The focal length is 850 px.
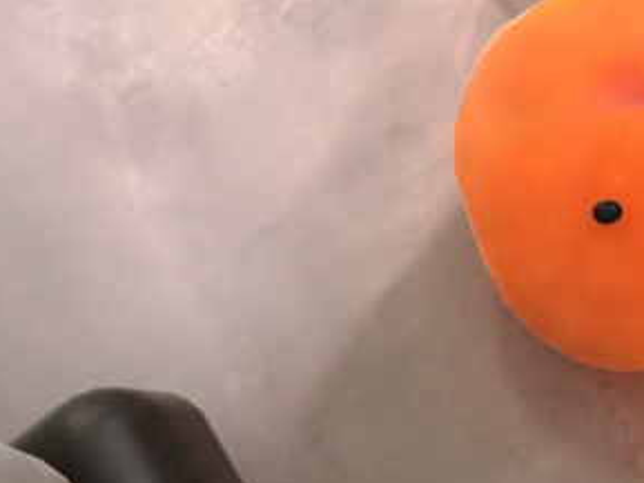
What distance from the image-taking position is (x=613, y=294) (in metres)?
0.23

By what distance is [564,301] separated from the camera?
0.24 metres

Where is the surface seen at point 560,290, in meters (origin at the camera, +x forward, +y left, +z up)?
(0.242, -0.070, -0.014)

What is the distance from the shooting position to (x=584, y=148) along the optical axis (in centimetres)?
22.7

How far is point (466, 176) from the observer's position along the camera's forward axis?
0.856ft

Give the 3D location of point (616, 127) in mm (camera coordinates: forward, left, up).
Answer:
(222, -80, 31)

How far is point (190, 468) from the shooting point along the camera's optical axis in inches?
10.55

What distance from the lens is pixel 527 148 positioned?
0.24 meters

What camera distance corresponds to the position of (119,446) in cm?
26.1

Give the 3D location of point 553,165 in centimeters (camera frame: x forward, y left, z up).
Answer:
(23.4, -6.5, 2.2)

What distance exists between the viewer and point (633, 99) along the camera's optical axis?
0.721 feet

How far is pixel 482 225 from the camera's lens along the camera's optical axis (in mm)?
258
